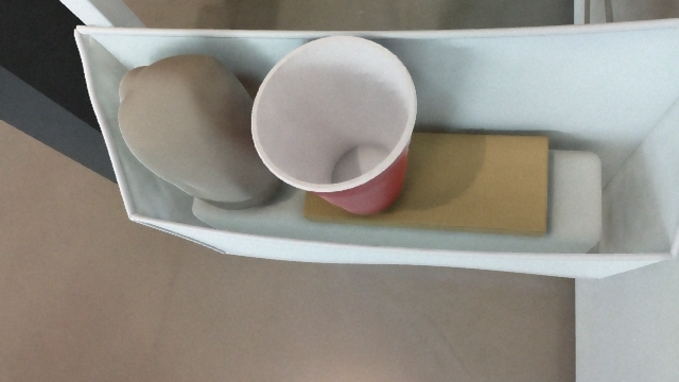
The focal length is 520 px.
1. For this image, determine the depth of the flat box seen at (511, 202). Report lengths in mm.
About 362 mm.
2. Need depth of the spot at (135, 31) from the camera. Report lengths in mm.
About 327 mm.
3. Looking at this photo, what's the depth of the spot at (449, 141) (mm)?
About 388 mm.
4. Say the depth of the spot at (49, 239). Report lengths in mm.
About 1042 mm.
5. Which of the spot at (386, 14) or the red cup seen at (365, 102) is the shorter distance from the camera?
The red cup seen at (365, 102).
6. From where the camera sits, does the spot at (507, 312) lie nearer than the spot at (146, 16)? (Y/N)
Y.
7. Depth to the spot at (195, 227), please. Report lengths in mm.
About 382 mm.
